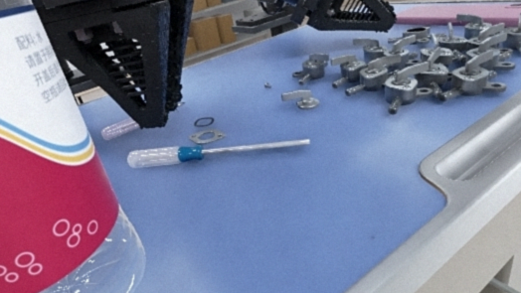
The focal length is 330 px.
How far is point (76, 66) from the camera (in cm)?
18.6
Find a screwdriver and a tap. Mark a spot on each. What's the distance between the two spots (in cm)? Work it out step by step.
Screwdriver: at (184, 157), depth: about 22.8 cm
Tap: at (396, 96), depth: about 24.1 cm
Difference in the image plane: about 15.7 cm
Depth difference = 24.1 - 22.8 = 1.3 cm
Total distance = sqrt(difference in the image plane^2 + depth difference^2) = sqrt(15.7^2 + 1.3^2) = 15.8 cm
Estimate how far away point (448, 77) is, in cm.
25.7
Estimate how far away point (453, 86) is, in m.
0.241
